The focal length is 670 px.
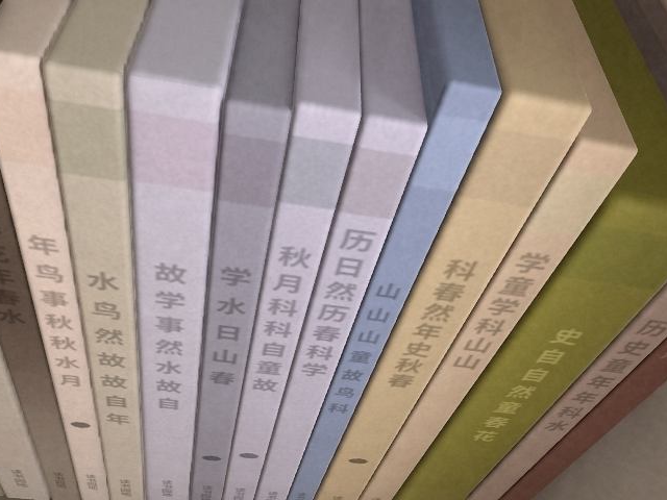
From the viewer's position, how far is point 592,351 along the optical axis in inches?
7.29

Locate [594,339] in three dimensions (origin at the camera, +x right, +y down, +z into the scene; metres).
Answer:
(0.071, 0.024, 0.180)

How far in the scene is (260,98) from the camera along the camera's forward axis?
0.125 metres

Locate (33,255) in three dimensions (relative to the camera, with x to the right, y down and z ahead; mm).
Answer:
(-71, 1, 157)

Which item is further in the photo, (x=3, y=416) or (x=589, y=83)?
(x=3, y=416)

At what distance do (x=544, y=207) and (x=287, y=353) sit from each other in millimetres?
83

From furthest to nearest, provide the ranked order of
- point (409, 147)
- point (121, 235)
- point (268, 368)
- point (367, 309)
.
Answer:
point (268, 368)
point (367, 309)
point (121, 235)
point (409, 147)

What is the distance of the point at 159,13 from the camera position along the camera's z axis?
0.133 meters

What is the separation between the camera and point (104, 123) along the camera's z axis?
0.414ft

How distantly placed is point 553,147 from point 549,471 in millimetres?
161

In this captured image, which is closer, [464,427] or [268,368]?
[268,368]

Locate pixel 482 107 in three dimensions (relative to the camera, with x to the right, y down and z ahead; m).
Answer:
(0.028, -0.026, 0.123)

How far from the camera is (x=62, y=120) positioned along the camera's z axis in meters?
0.126

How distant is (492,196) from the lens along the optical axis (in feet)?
0.459

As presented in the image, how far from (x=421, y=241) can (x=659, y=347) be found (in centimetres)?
8.3

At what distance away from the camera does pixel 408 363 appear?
0.625 ft

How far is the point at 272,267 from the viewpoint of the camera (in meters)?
0.159

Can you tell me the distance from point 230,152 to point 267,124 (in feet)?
0.034

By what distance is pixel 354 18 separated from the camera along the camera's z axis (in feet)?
0.481

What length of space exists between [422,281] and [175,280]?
0.061 meters

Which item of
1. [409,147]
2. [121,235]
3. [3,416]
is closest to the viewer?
[409,147]

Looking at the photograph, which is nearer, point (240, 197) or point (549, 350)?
point (240, 197)

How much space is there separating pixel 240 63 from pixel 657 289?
11.3 cm
